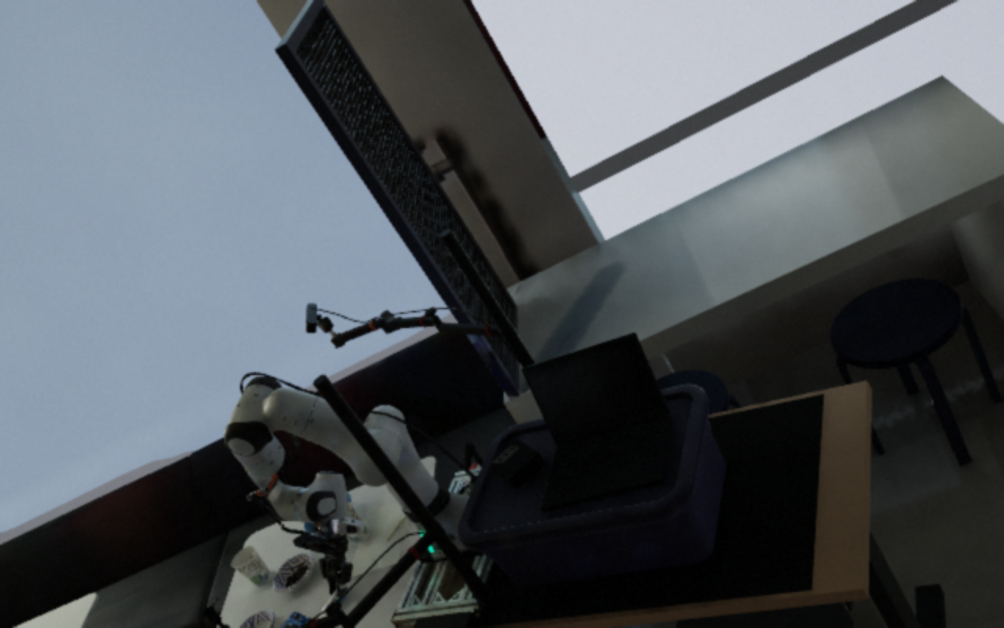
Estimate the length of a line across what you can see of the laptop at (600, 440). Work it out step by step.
Real size ≈ 34.8 cm
Edge pixels: (579, 350), (614, 495)
Size in pixels = √((614 − 579)² + (495 − 350)²) = 149 px
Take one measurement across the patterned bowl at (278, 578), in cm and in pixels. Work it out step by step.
Real size ≈ 14.8 cm
Edge pixels: (276, 591), (312, 555)
Size in pixels = √((312 − 276)² + (591 − 555)²) = 51 px
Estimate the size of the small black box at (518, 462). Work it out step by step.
Real size ≈ 10.2 cm
Edge pixels: (503, 478), (533, 449)
Size in pixels = √((533 − 503)² + (478 − 449)²) = 42 px
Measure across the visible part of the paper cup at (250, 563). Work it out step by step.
Real size ≈ 13.7 cm
Edge pixels: (238, 551), (268, 582)
Size in pixels = √((268 − 238)² + (582 − 551)²) = 43 px
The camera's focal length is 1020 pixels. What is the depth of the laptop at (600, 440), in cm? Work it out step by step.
Distance from the camera = focal length × real size / size in pixels = 1020 × 34.8 / 149 = 238.2 cm
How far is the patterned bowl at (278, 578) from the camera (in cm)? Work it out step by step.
Distance from the camera = focal length × real size / size in pixels = 1020 × 14.8 / 51 = 296.0 cm
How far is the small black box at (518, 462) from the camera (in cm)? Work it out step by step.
Distance from the camera = focal length × real size / size in pixels = 1020 × 10.2 / 42 = 247.7 cm
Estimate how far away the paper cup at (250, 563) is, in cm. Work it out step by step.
Distance from the camera = focal length × real size / size in pixels = 1020 × 13.7 / 43 = 325.0 cm
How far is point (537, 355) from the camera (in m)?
3.32
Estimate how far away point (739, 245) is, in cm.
322.2
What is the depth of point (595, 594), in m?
2.32
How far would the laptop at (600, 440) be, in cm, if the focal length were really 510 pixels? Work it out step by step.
Distance from the camera = focal length × real size / size in pixels = 510 × 34.8 / 149 = 119.1 cm
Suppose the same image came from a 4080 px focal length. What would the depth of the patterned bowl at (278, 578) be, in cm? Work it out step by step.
Distance from the camera = focal length × real size / size in pixels = 4080 × 14.8 / 51 = 1184.0 cm
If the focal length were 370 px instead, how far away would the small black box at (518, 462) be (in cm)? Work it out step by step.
Distance from the camera = focal length × real size / size in pixels = 370 × 10.2 / 42 = 89.9 cm
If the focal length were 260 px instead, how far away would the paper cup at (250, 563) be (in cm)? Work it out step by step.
Distance from the camera = focal length × real size / size in pixels = 260 × 13.7 / 43 = 82.8 cm
